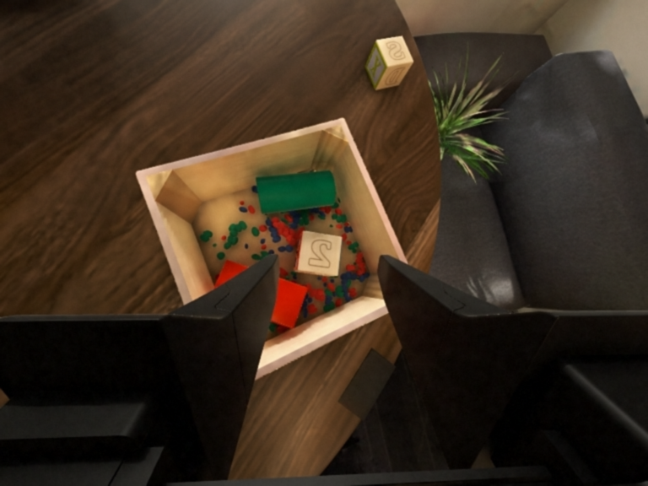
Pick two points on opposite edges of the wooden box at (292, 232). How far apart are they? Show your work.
Actual size ≈ 13.2 cm
Opposite edges: (176, 284), (378, 195)
Size in pixels = sqrt((378 - 176)^2 + (284 - 195)^2) = 221 px
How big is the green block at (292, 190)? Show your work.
Actual size ≈ 5.8 cm
Opposite edges: (258, 195), (334, 186)
Size in pixels = sqrt((334 - 258)^2 + (195 - 186)^2) = 77 px
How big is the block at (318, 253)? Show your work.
Actual size ≈ 3.5 cm
Opposite edges: (296, 250), (340, 256)
Size in pixels = sqrt((340 - 296)^2 + (256 - 250)^2) = 44 px
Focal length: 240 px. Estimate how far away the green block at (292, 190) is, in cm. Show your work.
Distance from the camera = focal length * actual size / size in pixels = 240 * 5.8 / 77 = 18.1 cm
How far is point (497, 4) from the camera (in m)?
0.926
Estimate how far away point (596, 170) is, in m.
0.745
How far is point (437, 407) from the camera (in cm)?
7.0
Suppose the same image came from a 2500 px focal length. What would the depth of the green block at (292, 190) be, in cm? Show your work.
Distance from the camera = focal length * actual size / size in pixels = 2500 * 5.8 / 77 = 188.3 cm
